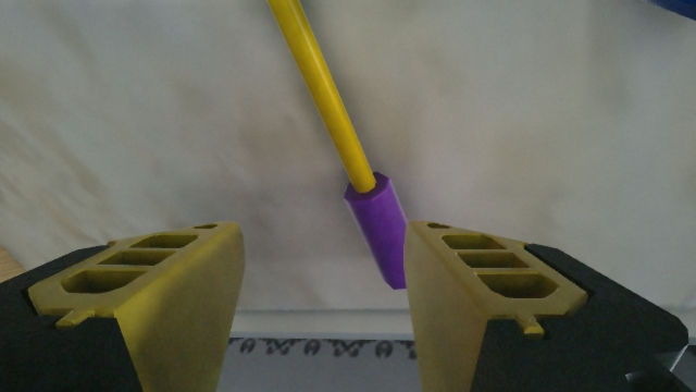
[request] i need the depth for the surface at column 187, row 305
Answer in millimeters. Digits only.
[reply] 83
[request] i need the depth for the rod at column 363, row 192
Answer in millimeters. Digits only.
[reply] 162
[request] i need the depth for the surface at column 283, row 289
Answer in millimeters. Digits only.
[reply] 240
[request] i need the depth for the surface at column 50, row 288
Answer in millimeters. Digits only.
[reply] 67
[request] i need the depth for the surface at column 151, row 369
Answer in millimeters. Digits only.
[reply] 71
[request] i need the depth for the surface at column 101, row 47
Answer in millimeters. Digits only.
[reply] 158
